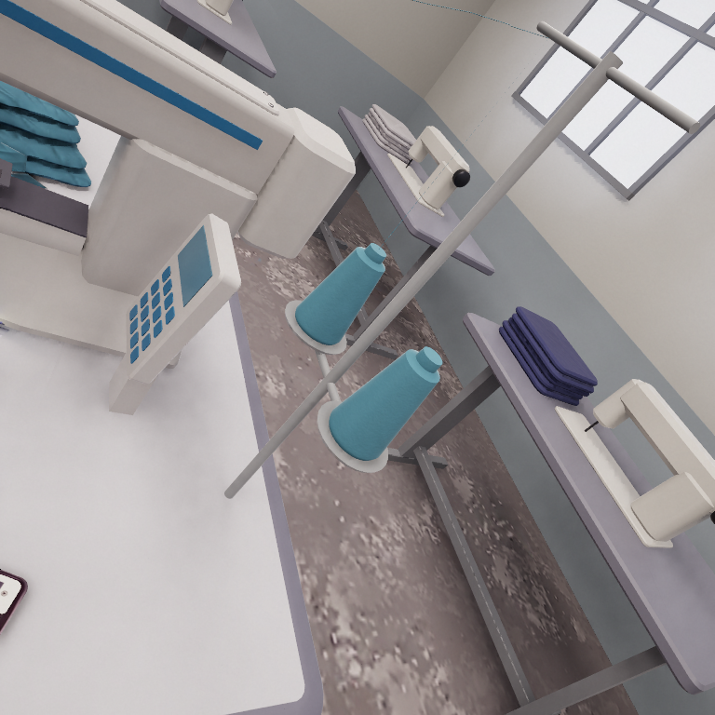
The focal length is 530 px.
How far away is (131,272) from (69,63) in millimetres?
253

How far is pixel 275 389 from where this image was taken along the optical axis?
2.128 metres

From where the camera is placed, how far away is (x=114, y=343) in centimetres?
73.7

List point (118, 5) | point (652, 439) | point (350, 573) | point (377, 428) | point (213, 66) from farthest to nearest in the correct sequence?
1. point (350, 573)
2. point (652, 439)
3. point (213, 66)
4. point (118, 5)
5. point (377, 428)

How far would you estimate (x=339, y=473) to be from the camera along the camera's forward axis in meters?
2.023

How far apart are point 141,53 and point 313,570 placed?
147.3 centimetres

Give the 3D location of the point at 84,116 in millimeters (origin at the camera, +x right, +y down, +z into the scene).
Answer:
(-293, -258, 571)

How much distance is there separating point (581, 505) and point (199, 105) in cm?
129.3

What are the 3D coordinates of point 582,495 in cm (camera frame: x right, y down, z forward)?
(59.4, 36.5, 140.7)

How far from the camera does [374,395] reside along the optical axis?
489 millimetres

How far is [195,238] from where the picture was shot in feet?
1.989

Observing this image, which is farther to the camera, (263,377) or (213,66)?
(263,377)

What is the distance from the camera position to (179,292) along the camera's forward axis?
58.8 centimetres

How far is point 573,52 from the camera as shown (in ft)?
1.424

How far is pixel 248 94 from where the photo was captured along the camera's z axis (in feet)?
2.007

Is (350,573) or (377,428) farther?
(350,573)

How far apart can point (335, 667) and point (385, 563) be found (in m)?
0.434
